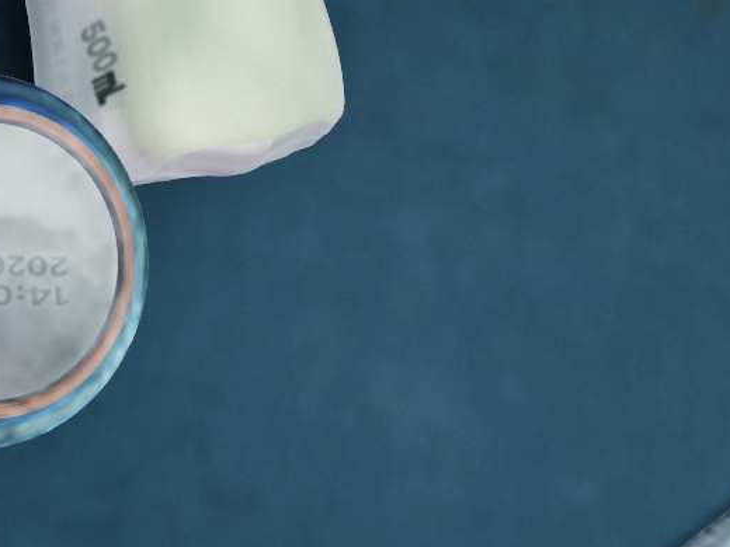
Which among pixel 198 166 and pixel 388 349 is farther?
pixel 388 349

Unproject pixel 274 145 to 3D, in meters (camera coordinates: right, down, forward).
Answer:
(-0.018, -0.026, 0.494)

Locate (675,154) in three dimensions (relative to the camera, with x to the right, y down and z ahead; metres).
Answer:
(0.079, -0.030, 0.622)

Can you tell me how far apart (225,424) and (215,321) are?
23 mm

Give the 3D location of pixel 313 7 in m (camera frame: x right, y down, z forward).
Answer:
(-0.011, -0.055, 0.502)

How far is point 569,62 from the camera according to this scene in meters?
0.60

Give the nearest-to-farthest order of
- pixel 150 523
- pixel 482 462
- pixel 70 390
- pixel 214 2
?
pixel 70 390 < pixel 214 2 < pixel 150 523 < pixel 482 462

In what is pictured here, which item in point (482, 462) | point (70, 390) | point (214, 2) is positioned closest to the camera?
point (70, 390)

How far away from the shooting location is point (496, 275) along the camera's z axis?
59.4 cm

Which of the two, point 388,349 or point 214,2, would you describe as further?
point 388,349

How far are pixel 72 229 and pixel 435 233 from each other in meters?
0.18

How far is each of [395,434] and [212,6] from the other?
13.6 centimetres

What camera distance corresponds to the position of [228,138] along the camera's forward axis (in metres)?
0.49

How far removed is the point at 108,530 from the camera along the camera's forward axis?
1.772ft

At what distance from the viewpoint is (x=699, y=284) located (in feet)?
2.05

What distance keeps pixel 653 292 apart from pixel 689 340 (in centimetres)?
1.7

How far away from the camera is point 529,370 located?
1.964 ft

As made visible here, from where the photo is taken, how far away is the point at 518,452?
597mm

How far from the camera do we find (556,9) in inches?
23.74

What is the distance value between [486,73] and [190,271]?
9.4cm

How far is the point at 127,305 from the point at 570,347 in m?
0.21

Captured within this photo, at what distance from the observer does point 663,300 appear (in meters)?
0.62

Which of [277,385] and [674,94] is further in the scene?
[674,94]
